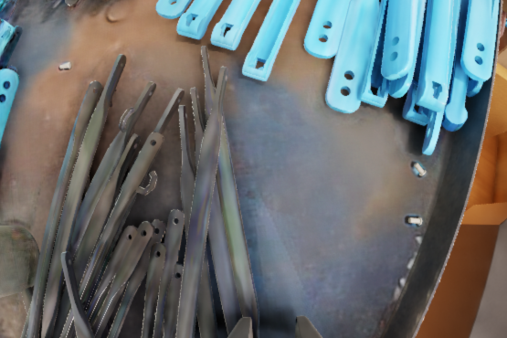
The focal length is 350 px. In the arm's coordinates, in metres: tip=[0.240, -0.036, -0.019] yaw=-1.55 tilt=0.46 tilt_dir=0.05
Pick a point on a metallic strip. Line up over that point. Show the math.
Metallic strip: pixel (242, 283)
Spot straight below the gripper: (274, 325)
Error right in the picture: about -0.010 m
Error up in the picture: about 0.015 m
Picture right, in the arm's axes = (cos(yaw), sin(yaw)) = (cos(-1.55), sin(-1.55)) = (0.021, -1.000)
Picture up, in the arm's axes = (-sin(yaw), cos(yaw)) = (1.000, 0.021)
Move = error right * picture right + error up * picture up = -0.010 * (0.021, -1.000) + 0.015 * (1.000, 0.021) = (0.015, 0.010) m
New position = tip + move = (0.240, -0.036) + (0.015, 0.010) = (0.255, -0.026) m
Length of the move = sqrt(0.015^2 + 0.010^2) = 0.018 m
Lined up already (within 0.02 m)? 0.018 < 0.02, so yes
